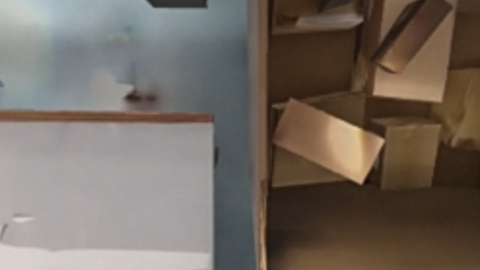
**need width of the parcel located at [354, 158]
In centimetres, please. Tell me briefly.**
My estimate is 8.4 centimetres.

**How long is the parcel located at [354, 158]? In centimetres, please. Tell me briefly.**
I'd guess 17.6 centimetres.

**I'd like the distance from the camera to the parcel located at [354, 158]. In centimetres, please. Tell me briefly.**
Looks like 66.3 centimetres.

